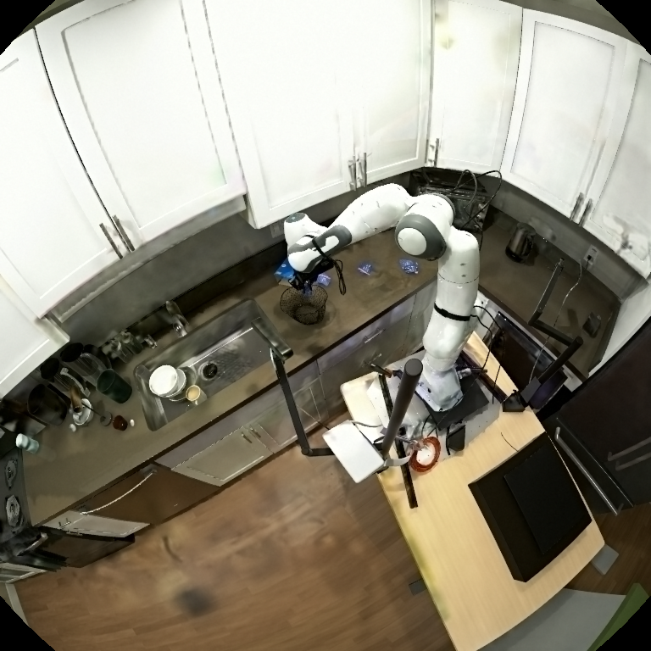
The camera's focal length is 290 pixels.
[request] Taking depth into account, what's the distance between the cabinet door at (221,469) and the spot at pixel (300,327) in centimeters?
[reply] Around 93.7 cm, point to point.
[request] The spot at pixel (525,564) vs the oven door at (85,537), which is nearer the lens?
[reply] That's the spot at pixel (525,564).
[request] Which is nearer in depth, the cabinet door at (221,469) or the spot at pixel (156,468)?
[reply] Closer: the spot at pixel (156,468)
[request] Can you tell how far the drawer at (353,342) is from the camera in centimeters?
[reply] It's roughly 133.2 cm from the lens.
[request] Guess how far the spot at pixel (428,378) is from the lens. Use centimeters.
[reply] The depth is 97.7 cm.
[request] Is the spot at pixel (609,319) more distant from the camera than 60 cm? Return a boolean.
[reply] True
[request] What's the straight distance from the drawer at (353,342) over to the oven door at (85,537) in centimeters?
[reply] approx 199.7 cm
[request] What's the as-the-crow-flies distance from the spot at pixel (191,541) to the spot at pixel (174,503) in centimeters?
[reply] Roughly 36.8 cm.
